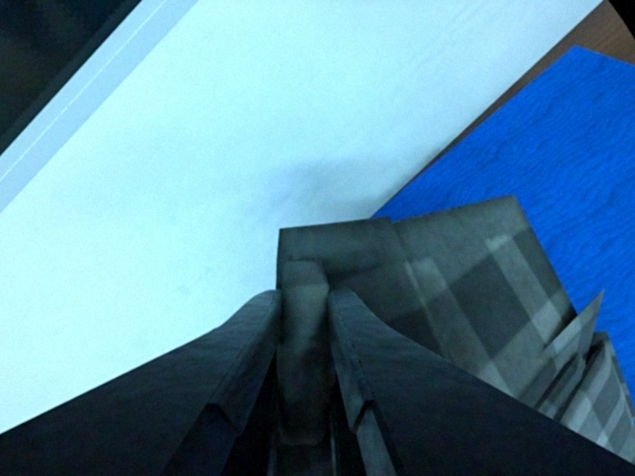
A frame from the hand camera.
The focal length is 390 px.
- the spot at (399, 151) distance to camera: 21.0 inches.
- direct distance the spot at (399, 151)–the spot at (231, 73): 10.1 inches.
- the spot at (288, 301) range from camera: 3.5 inches.
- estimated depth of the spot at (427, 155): 22.1 inches.
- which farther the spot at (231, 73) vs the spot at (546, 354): The spot at (231, 73).
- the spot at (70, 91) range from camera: 13.4 inches.
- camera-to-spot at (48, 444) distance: 1.3 inches.
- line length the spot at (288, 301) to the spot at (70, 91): 14.1 inches.
